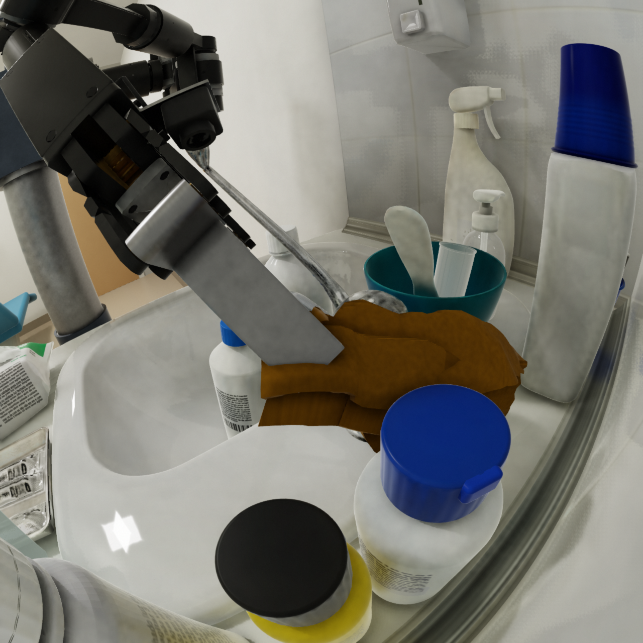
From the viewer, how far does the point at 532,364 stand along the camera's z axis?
9.32 inches

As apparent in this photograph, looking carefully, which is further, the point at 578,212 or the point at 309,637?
the point at 578,212

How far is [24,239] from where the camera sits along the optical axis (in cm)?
46.8

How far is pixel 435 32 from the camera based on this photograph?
0.29 metres

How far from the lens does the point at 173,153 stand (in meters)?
0.08

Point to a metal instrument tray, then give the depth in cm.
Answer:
(11, 454), 22.5 cm

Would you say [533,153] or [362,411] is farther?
[533,153]

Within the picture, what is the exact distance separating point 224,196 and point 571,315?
4.422 ft

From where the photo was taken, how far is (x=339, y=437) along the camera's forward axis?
22.7 centimetres

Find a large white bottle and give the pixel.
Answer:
(582, 289)

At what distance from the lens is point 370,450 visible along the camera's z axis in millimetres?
214

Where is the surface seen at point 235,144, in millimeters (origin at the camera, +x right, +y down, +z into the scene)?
(-306, -628, 1016)

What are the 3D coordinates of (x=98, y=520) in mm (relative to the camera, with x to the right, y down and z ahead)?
(-164, 146, 169)

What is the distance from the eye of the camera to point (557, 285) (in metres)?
0.19

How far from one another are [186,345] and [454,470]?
486 millimetres

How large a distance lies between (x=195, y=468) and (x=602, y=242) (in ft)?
1.07

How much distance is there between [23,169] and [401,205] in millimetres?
762

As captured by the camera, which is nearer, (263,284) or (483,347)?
(263,284)

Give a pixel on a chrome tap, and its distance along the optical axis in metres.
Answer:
[336, 294], 0.201 metres

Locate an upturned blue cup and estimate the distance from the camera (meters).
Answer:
[603,121], 0.124 meters

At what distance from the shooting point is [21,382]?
27.5 cm
